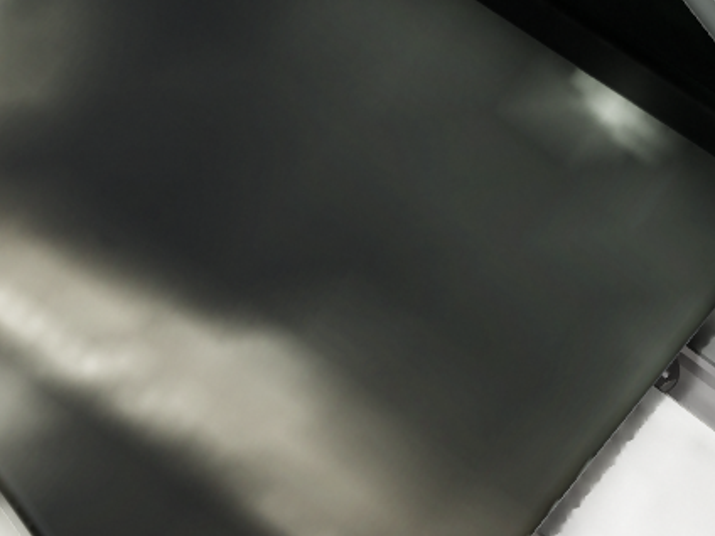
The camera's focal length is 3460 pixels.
Depth estimate for point (336, 486), please. Give it in millimetres. Say it as you would aloud.
Five hundred twenty-six millimetres
For this image, determine the depth of point (537, 393). Give it in millimetres. Say it as you would aloud.
Five hundred thirty-six millimetres
How far is point (295, 63) from where the picture was taken (millimetres)? Say it as you would aloud.
Five hundred forty-one millimetres
What distance is point (393, 230) from the camera at (millimetres)? Say it as you would aloud.
Five hundred thirty-seven millimetres
Depth to point (655, 348), please. Give it in millimetres. Say it as you would aloud.
Five hundred forty-one millimetres
Please tell me the depth of point (319, 31) as seen from the camera. Give it in millimetres. Say it as you would aloud.
Five hundred forty-three millimetres
